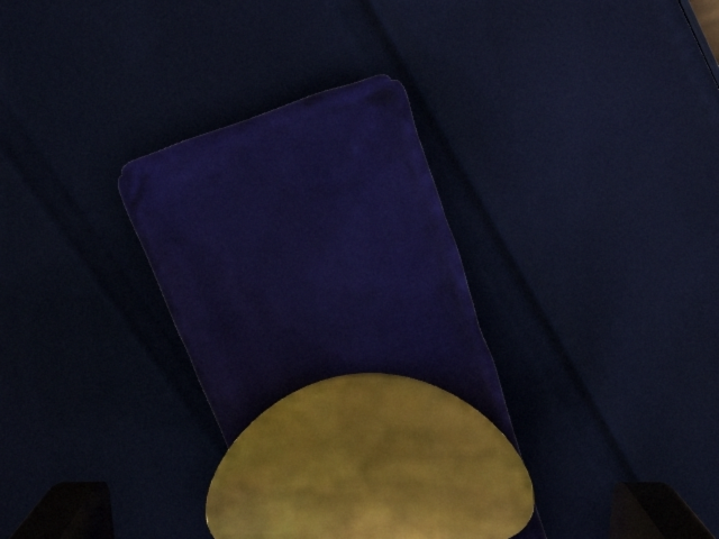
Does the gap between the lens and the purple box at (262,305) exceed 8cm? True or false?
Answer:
true
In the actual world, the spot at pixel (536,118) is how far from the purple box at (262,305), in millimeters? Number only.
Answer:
67
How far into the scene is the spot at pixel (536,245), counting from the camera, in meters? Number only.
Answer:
0.132
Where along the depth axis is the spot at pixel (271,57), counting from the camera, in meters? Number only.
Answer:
0.124
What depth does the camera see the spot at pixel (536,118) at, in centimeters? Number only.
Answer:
12.6
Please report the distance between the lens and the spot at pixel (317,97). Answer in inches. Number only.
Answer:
3.8
